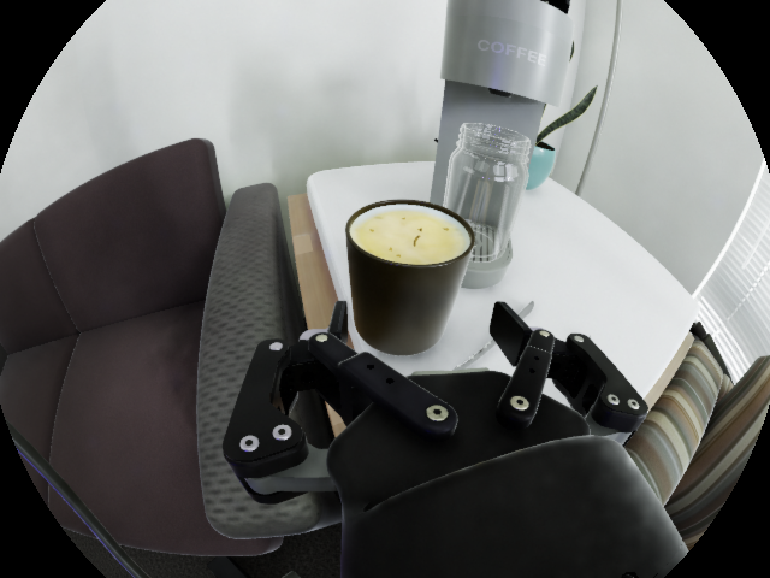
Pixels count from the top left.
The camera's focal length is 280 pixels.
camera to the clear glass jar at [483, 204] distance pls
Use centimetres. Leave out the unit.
23
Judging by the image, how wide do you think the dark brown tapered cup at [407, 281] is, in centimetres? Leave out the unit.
8
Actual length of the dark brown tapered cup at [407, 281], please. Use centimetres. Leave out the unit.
12
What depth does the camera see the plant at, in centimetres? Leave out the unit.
42
